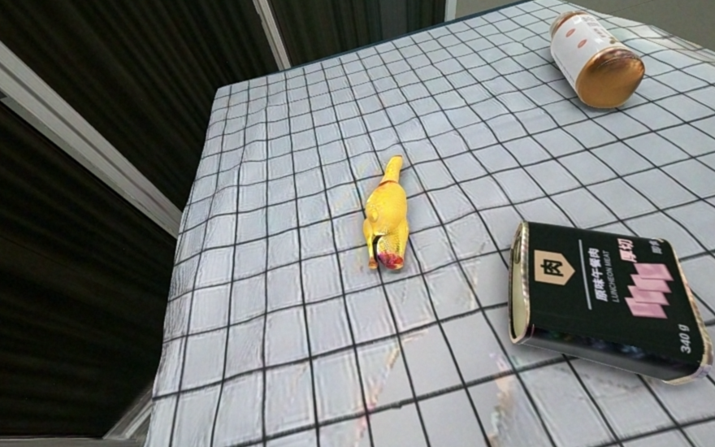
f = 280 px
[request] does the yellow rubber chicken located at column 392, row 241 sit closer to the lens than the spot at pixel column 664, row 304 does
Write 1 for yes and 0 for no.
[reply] 0
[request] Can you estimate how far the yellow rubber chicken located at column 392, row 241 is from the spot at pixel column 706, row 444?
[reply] 231mm
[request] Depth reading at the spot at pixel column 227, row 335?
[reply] 256mm
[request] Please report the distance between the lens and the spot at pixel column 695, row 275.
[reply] 224mm
